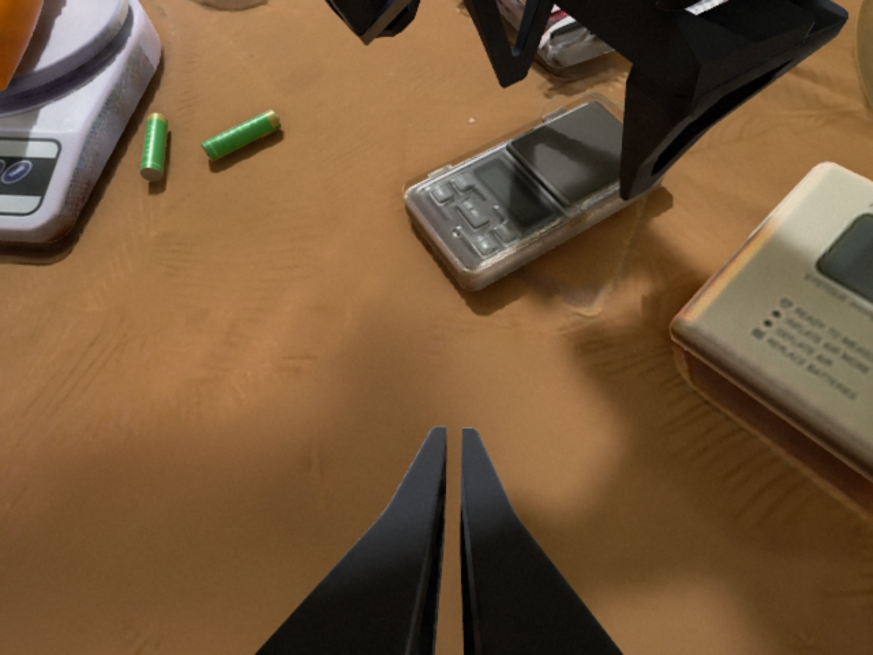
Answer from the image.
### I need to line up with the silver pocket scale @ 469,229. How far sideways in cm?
From here, 0.4 centimetres right.

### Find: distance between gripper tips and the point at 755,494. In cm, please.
The point at 755,494 is 13.8 centimetres away.

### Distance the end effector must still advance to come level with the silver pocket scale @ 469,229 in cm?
Close to 12.9 centimetres.

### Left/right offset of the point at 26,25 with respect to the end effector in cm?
About 23.0 centimetres left.

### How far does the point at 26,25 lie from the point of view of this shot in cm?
Close to 25.2 centimetres.

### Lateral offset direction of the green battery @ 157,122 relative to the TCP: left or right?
Left, as far as I can tell.

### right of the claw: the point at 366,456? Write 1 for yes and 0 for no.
0

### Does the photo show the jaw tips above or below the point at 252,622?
The jaw tips appear above the point at 252,622 in the photo.

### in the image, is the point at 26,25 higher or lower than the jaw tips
In the image, the point at 26,25 appears higher than the jaw tips.

